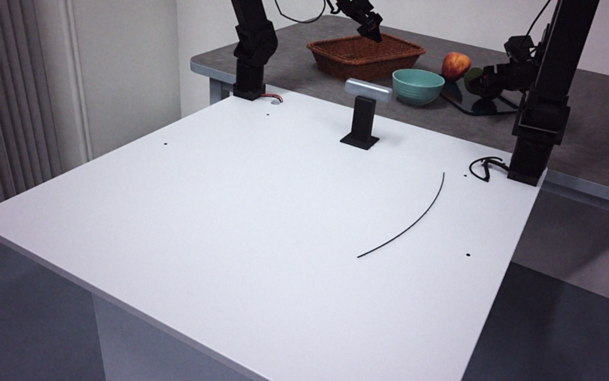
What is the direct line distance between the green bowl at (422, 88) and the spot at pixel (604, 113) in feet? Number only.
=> 1.6
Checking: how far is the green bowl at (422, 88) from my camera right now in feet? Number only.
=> 4.0
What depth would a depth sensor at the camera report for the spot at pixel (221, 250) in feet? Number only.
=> 2.4
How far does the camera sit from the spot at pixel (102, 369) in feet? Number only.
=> 4.8
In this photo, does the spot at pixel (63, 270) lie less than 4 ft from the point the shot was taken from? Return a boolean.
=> true
